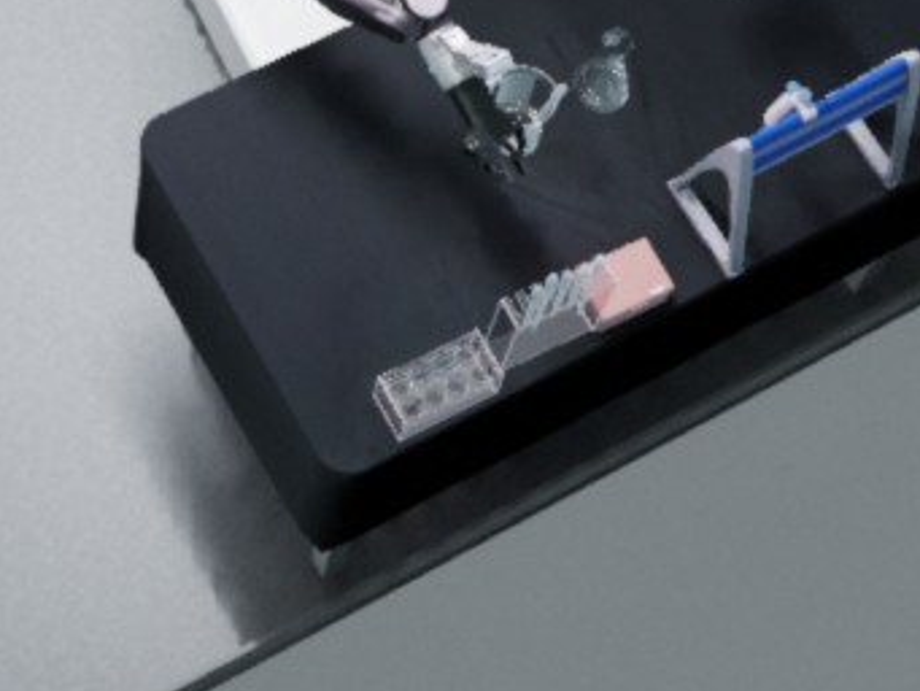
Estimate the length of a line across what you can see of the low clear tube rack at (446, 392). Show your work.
Actual size: about 17.1 cm
Edge pixels: (380, 412), (493, 356)
Apparent size = sqrt((493 - 380)^2 + (412 - 356)^2) = 126 px
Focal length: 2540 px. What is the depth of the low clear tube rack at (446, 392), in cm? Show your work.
Depth = focal length * actual size / apparent size = 2540 * 17.1 / 126 = 344.7 cm
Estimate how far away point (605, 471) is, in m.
4.226
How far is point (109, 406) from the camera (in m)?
4.195
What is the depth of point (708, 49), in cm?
372.0
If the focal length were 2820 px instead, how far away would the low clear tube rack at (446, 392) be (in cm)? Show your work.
Depth = focal length * actual size / apparent size = 2820 * 17.1 / 126 = 382.7 cm
